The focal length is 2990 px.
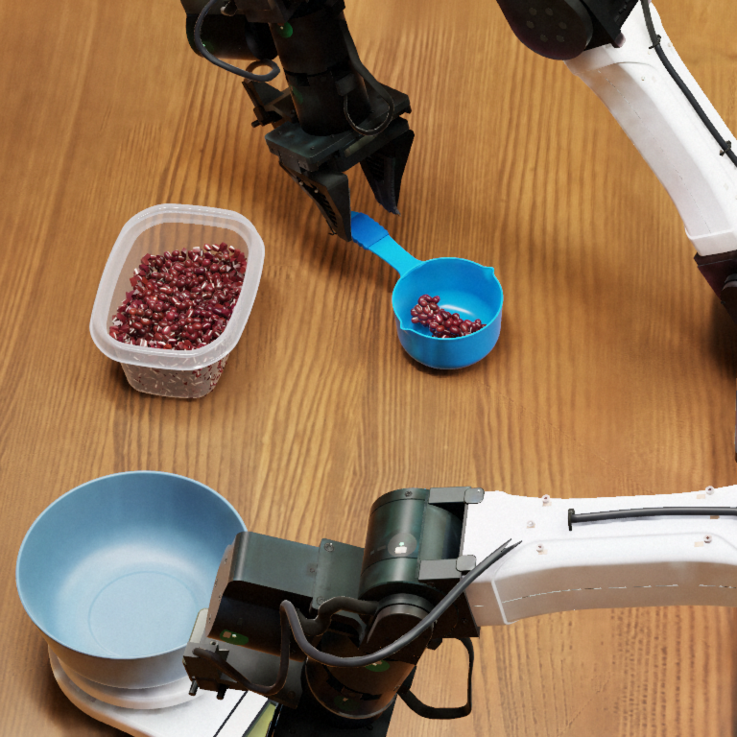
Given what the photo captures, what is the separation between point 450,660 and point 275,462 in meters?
0.231

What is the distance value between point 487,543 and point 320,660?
0.391 feet

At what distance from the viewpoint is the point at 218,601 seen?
5.664ft

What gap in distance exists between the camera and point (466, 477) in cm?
227.7

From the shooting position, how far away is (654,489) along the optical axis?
2260mm

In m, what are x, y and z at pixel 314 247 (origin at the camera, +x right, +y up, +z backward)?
(-0.044, 0.099, -2.442)

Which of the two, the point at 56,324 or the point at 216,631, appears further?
the point at 56,324

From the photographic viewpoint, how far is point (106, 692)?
2.115 metres

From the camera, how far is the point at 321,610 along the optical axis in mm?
1693

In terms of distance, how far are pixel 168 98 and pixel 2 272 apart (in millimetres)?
235

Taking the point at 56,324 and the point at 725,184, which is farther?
the point at 56,324

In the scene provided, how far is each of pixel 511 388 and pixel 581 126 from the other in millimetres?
296

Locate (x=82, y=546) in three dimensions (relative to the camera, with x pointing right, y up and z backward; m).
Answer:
(-0.209, -0.130, -2.179)

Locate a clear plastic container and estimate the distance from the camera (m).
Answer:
(151, 227), 2.379 m

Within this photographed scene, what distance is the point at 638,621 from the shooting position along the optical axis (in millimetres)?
2181

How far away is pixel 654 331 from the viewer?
2365mm

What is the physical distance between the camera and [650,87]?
2.115 metres

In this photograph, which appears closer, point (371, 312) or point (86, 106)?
point (371, 312)
